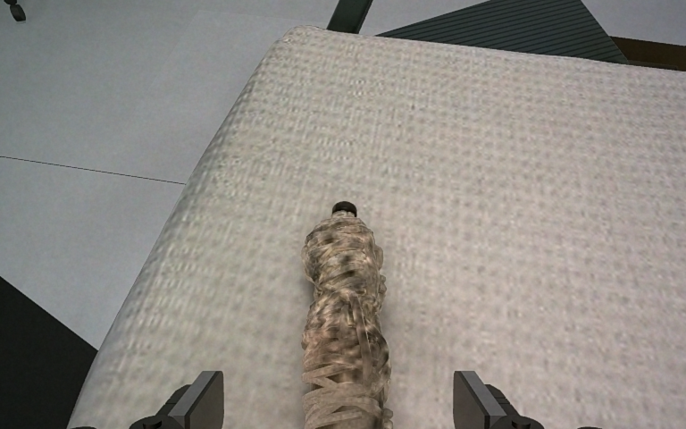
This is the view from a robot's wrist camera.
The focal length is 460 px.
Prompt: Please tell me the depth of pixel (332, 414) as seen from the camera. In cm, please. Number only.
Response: 18.4

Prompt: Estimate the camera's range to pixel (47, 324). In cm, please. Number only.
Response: 32.3

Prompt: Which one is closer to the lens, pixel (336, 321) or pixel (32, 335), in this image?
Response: pixel (336, 321)

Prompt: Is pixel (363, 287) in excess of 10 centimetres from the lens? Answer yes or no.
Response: Yes.

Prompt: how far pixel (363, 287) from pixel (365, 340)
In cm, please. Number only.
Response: 3.5

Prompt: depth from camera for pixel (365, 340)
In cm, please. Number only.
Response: 17.9

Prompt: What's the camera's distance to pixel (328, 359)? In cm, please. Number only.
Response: 18.6

